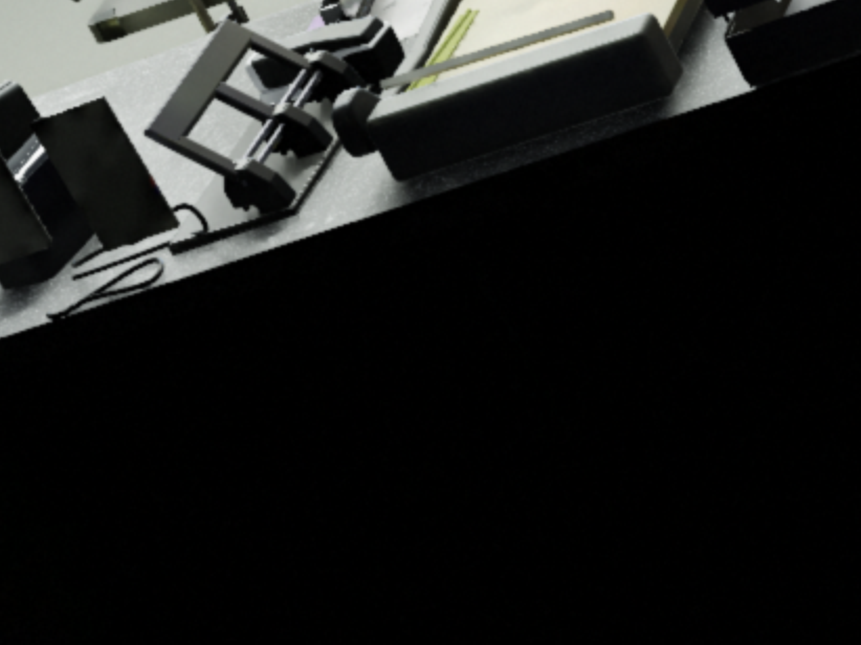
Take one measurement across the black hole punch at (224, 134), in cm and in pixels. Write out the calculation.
Actual span ≈ 16.8 cm
Opposite edges: (167, 96), (311, 193)
Span in pixels = √((311 - 167)² + (193 - 96)²) = 174 px
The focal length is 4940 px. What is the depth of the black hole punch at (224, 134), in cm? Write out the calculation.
Distance = focal length × actual span / span in pixels = 4940 × 16.8 / 174 = 477.0 cm
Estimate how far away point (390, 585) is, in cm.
478.2
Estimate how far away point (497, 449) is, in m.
4.676
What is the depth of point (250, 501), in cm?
477.4
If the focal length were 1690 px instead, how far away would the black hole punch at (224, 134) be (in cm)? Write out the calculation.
Distance = focal length × actual span / span in pixels = 1690 × 16.8 / 174 = 163.2 cm
